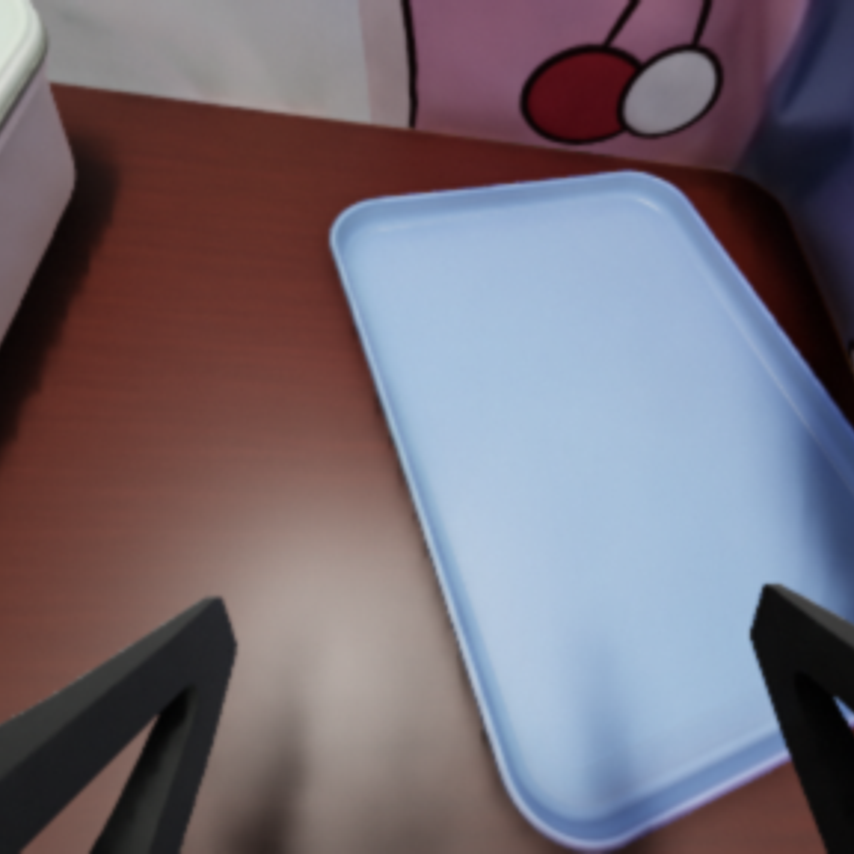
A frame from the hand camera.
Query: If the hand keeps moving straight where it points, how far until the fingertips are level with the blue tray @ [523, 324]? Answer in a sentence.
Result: The along-axis distance from the fingertips to the blue tray @ [523, 324] works out to 21.2 cm.
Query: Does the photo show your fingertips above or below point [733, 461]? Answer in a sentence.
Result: The fingertips appear below point [733, 461] in the photo.
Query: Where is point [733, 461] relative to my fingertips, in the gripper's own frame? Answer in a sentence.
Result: Measured from the fingertips in the gripper's frame, point [733, 461] lies 12.5 cm to the right, 6.3 cm down and 16.0 cm forward.
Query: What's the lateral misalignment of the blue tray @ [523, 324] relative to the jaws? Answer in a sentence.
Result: The sideways correction needed to align the end effector with the blue tray @ [523, 324] is 2.3 cm to the right.
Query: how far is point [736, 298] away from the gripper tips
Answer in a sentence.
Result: Measured from the fingertips, point [736, 298] is 28.5 cm away.
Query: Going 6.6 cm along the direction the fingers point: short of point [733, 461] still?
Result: yes
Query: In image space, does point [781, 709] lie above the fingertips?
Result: No.
